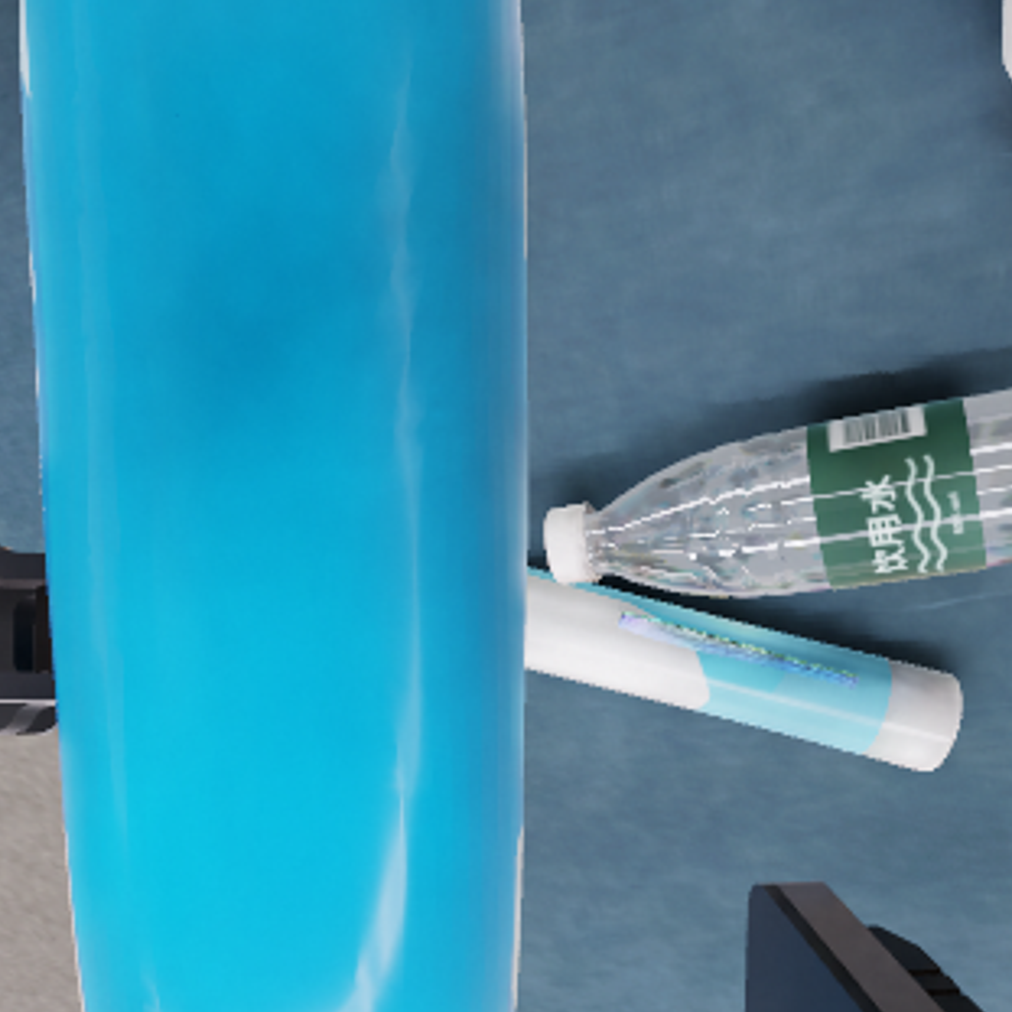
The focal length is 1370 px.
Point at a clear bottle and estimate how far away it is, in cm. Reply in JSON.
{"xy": [789, 492], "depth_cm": 50.7}
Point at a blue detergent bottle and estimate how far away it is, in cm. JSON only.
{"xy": [314, 779], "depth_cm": 14.7}
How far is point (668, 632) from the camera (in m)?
0.59
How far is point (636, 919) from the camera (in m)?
0.81
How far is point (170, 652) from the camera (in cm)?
14.6
